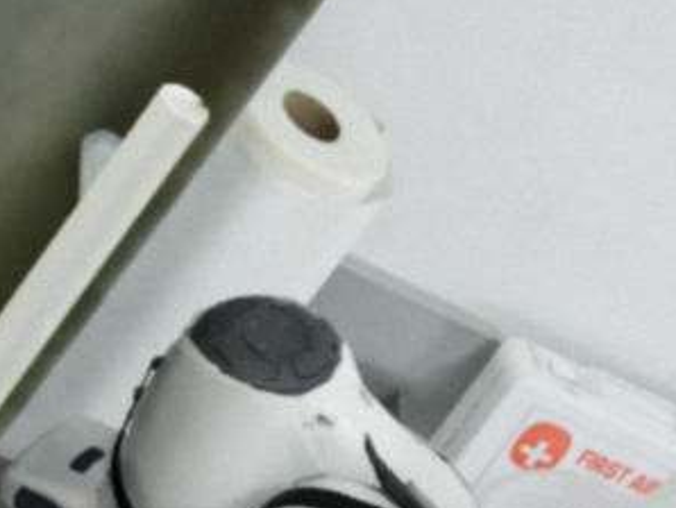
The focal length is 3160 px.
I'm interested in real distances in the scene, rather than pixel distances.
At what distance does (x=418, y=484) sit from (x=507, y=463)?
0.634 m

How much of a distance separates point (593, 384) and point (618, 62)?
0.226 meters

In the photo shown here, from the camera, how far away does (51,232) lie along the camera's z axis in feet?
3.924

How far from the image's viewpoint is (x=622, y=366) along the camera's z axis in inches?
86.56

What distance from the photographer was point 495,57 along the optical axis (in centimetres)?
204.1

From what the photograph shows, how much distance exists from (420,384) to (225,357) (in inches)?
28.39

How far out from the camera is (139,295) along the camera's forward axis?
5.969 feet

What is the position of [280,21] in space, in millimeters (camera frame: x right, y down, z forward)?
(-21, -85, 1149)

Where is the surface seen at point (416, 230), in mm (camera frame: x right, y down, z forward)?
(53, -16, 2120)

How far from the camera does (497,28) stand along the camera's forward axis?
2027mm

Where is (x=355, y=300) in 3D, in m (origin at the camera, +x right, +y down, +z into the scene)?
(0.011, 0.031, 2.129)

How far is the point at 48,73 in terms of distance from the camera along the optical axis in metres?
1.153

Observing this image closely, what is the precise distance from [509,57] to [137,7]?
0.922 metres

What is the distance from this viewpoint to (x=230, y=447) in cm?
147.5

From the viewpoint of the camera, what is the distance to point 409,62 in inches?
80.30

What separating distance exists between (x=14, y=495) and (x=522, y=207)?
623 millimetres

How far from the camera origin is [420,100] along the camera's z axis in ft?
6.752
